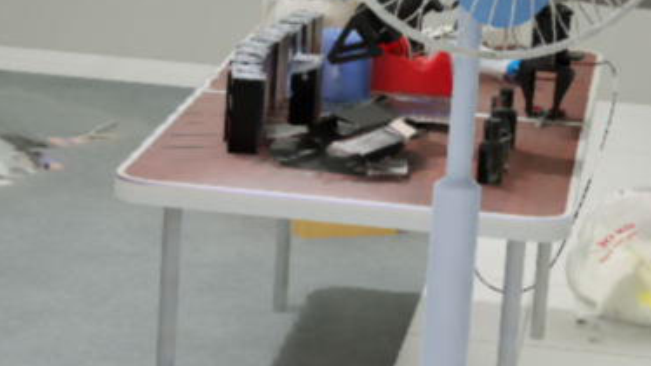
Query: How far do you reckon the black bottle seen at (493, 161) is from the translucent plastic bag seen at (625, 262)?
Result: ~1.22m
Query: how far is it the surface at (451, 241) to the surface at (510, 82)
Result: ~1.23m
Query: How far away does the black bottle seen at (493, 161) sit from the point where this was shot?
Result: ~3.33m
